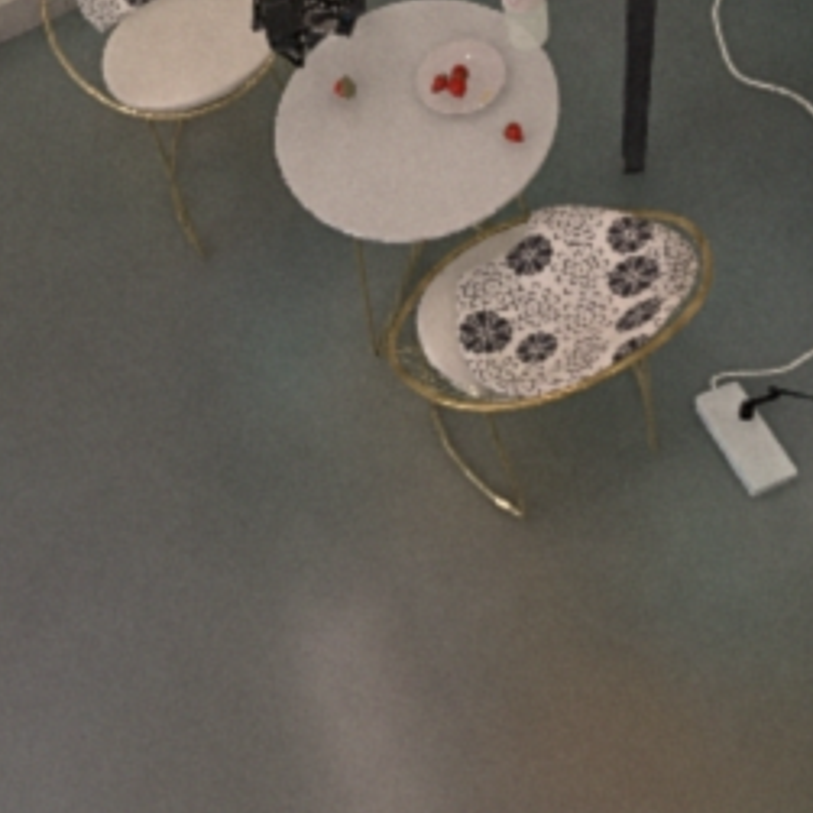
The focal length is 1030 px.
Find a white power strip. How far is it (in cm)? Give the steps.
Position in the image: (753, 471)
Edges: (729, 382), (775, 485)
Size in pixels = √((775 - 729)² + (485 - 382)²) = 113 px
Actual size ≈ 23.7 cm
Depth = focal length · actual size / size in pixels = 1030 · 23.7 / 113 = 216.0 cm
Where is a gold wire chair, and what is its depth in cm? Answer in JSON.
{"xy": [707, 276], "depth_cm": 156.4}
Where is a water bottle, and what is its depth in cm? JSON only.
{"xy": [523, 27], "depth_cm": 160.2}
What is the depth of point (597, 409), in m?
2.258
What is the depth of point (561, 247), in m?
1.853
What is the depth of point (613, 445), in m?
2.220
